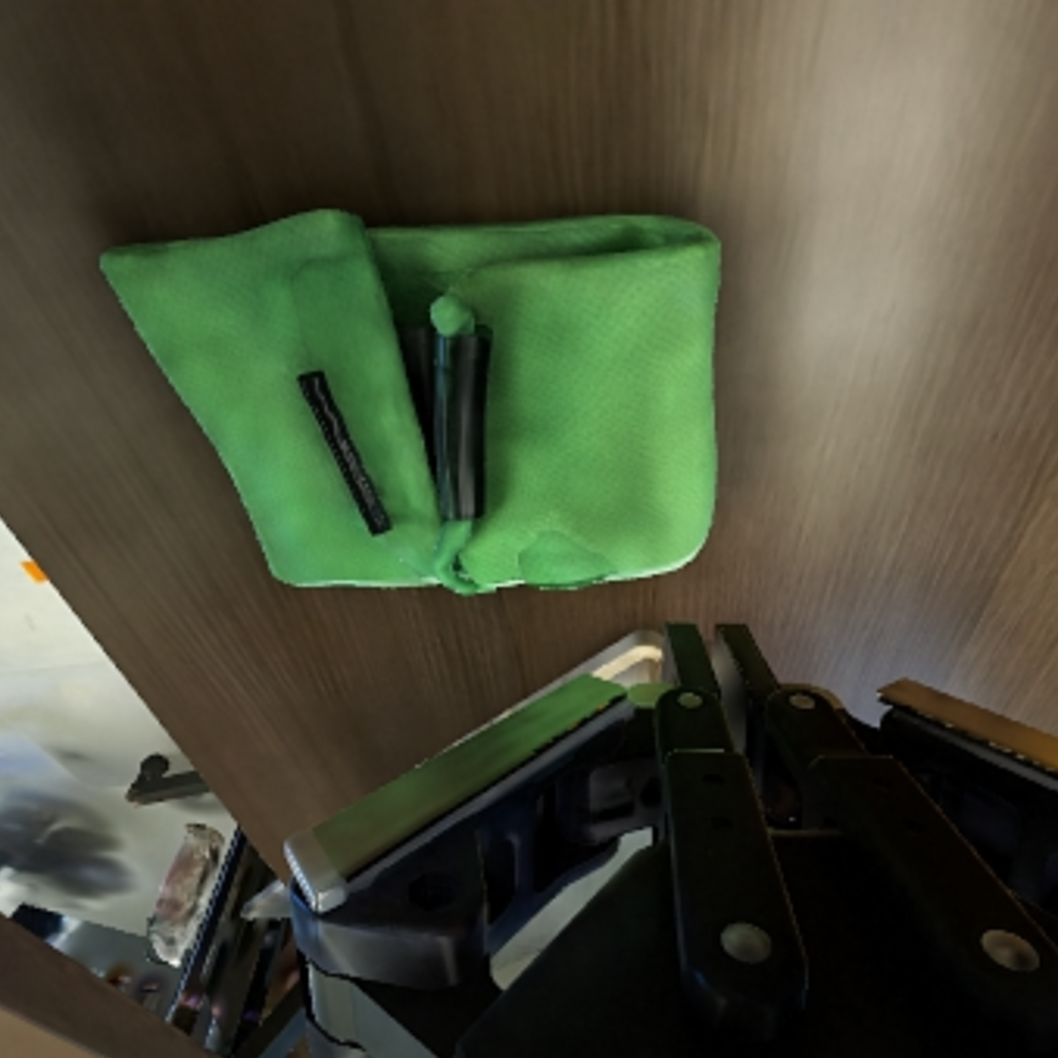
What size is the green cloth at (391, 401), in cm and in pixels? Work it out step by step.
Actual span ~ 13.3 cm
Endpoints: (181, 398), (714, 408)
Span in pixels = sqrt((714 - 181)**2 + (408 - 398)**2) = 533 px
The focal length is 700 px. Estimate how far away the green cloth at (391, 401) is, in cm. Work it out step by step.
Distance from the camera = focal length * actual span / span in pixels = 700 * 13.3 / 533 = 17.5 cm
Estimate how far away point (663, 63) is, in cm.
14.9
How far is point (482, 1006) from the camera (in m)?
0.076
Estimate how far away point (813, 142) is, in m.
0.159
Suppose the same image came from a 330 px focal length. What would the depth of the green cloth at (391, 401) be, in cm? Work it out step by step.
Distance from the camera = focal length * actual span / span in pixels = 330 * 13.3 / 533 = 8.2 cm
